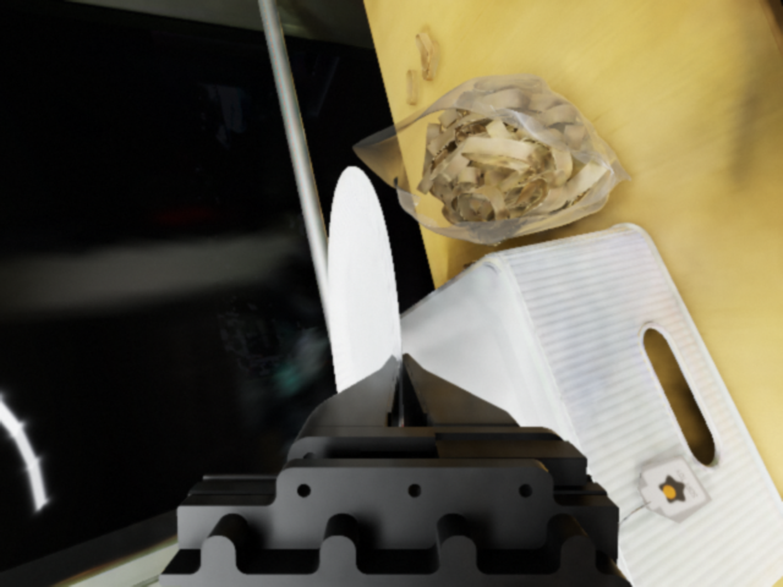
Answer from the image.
Lining up the fingers on the packed rubber band located at column 491, row 149 means moving them 69 mm to the right and 134 mm up.
In camera coordinates, the packed rubber band located at column 491, row 149 has a depth of 262 mm.
